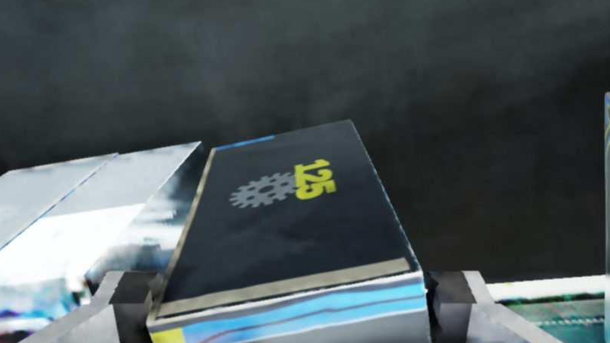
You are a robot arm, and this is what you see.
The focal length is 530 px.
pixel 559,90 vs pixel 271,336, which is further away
pixel 559,90

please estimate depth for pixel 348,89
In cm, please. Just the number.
35.2

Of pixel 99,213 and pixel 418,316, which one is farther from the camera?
pixel 99,213

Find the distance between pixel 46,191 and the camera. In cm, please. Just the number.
27.8

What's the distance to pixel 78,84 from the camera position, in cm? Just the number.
38.0

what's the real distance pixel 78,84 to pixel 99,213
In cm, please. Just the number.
18.1

